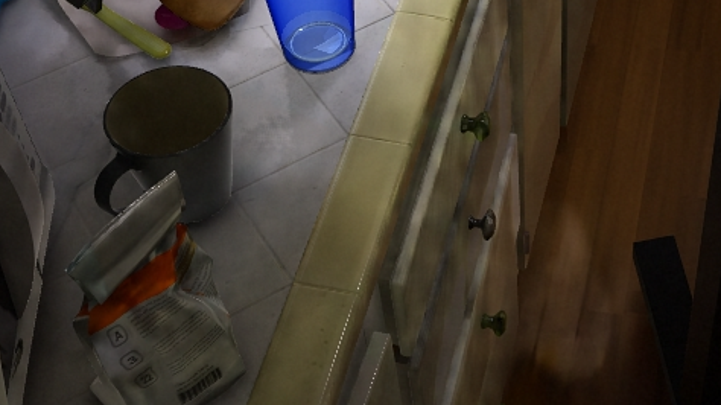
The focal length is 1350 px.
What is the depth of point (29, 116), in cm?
115.8
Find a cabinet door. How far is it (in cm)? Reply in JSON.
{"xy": [540, 146], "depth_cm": 204.4}
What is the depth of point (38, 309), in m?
1.024
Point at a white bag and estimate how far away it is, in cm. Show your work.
Pixel: (130, 322)
Edge pixels: (76, 333), (217, 290)
Size in pixels = sqrt((217 - 76)^2 + (333 - 290)^2) = 147 px
Actual size ≈ 10.0 cm
Distance = focal length * actual size / size in pixels = 1350 * 10.0 / 147 = 91.8 cm
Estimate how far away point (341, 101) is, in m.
1.168
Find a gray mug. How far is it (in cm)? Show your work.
Pixel: (174, 119)
Edge pixels: (106, 138), (232, 147)
Size in pixels = sqrt((232 - 106)^2 + (147 - 138)^2) = 126 px
Actual size ≈ 9.3 cm
Distance = focal length * actual size / size in pixels = 1350 * 9.3 / 126 = 99.6 cm
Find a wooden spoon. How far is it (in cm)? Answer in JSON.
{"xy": [203, 2], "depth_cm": 122.7}
